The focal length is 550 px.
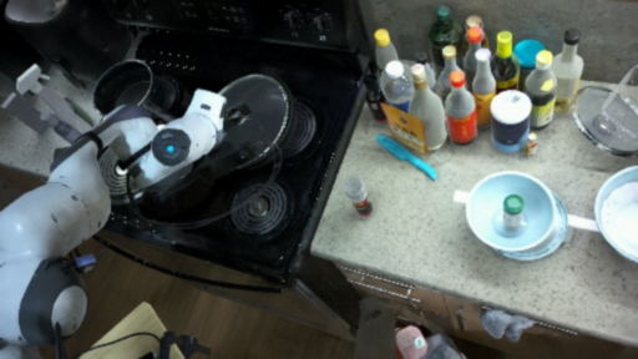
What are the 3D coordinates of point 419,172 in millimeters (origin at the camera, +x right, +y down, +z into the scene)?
(249, -17, 1370)

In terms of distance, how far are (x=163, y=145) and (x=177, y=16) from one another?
0.641m

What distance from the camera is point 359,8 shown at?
139.5 cm

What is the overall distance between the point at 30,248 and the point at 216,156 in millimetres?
469

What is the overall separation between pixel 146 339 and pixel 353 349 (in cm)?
96.2

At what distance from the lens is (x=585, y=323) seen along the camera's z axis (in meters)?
1.123

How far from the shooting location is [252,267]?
1316 millimetres

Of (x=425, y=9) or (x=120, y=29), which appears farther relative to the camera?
(x=120, y=29)

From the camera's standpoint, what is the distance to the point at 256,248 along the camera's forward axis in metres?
1.347

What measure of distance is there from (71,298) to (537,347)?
1309mm

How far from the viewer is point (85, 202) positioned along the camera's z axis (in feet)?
2.795

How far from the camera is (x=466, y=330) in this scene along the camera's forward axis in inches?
68.39

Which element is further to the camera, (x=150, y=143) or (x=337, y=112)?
(x=337, y=112)

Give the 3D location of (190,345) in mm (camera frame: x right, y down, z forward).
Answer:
(-317, 409, 1358)

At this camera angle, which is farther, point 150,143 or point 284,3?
point 284,3

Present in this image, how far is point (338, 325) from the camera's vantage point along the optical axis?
175.7cm

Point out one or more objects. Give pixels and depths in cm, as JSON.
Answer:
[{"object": "bottle", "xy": [456, 126], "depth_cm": 128.6}, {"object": "upturned pot lid", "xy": [582, 102], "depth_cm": 126.8}]

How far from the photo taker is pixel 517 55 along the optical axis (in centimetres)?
126.4
